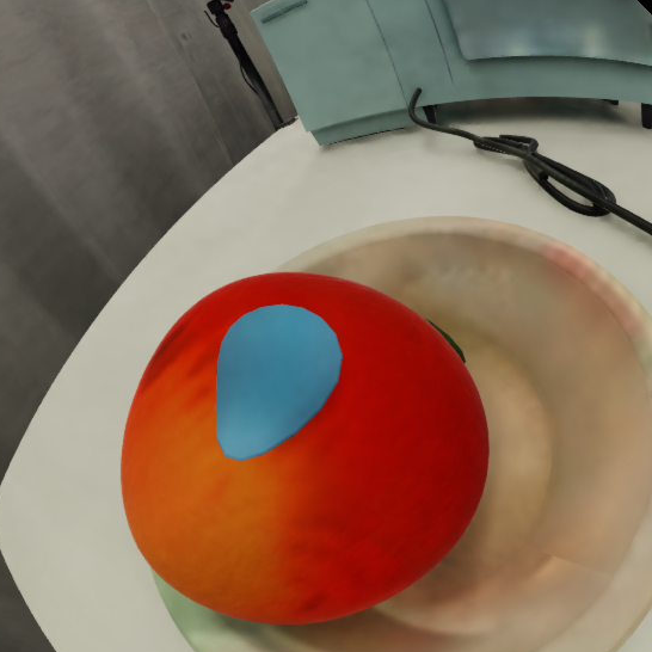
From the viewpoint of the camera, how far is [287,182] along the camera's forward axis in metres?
0.341

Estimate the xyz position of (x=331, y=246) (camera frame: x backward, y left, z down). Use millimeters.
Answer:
(-126, -2, -31)

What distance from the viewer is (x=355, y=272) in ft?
0.412

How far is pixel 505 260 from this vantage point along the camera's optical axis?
97 mm

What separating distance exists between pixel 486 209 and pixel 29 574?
1.253 ft

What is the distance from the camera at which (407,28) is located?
0.232 meters

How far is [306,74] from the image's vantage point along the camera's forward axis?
306mm

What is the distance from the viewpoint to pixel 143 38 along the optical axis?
1.412 feet

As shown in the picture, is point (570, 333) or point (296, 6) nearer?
point (570, 333)

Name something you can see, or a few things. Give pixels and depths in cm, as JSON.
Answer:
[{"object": "black cord", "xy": [541, 172], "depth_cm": 16.8}, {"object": "red toy fruit", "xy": [294, 479], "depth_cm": 3.5}]

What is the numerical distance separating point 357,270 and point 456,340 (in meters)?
0.047

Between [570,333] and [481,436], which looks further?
[570,333]

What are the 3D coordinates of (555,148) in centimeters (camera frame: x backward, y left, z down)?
(-21.0, -20.4, -15.8)

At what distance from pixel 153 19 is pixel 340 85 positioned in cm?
58.1

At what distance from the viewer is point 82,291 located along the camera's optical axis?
0.490 meters

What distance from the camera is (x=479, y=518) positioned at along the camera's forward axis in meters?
0.078

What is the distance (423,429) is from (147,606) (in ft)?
0.457
